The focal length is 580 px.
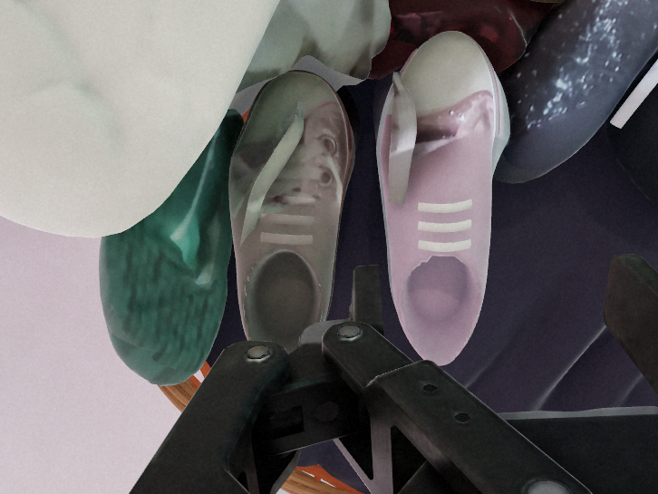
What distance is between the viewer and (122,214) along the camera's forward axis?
0.239 meters

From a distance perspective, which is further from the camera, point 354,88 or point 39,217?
point 354,88

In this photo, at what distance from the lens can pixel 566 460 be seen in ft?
0.270

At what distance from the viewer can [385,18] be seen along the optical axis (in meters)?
0.245

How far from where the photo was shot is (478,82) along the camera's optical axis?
0.238 metres

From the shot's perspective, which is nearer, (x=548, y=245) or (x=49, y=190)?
(x=49, y=190)

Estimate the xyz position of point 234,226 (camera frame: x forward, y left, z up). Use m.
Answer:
(0.263, 0.042, 0.009)

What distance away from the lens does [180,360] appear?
1.169 ft

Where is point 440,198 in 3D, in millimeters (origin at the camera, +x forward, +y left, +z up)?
(234, -45, 20)

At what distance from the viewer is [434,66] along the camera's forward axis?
0.779 ft

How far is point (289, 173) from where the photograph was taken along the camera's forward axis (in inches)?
10.02

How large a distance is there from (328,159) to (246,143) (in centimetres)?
3.7

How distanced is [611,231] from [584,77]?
129 mm

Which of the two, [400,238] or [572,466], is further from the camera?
[400,238]

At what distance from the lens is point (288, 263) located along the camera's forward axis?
0.939ft

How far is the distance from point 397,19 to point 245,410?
19.8cm

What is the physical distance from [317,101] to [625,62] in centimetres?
13.2
